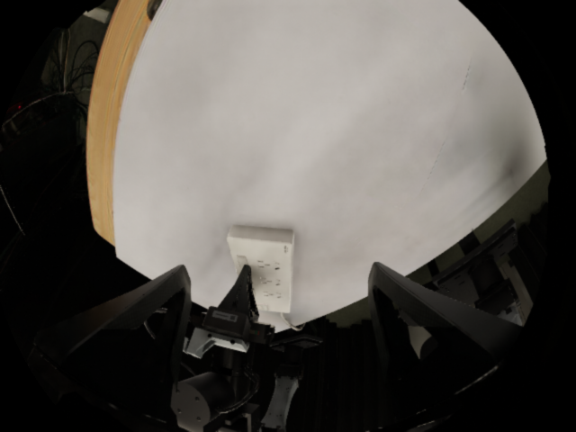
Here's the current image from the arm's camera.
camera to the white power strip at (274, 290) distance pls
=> roughly 332 millimetres
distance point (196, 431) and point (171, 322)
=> roughly 181 millimetres
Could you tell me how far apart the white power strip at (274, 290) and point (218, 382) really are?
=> roughly 181 millimetres
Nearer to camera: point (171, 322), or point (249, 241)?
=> point (171, 322)
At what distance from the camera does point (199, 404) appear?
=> roughly 131 millimetres
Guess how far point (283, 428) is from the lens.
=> roughly 306 millimetres
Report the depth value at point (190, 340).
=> roughly 162 millimetres
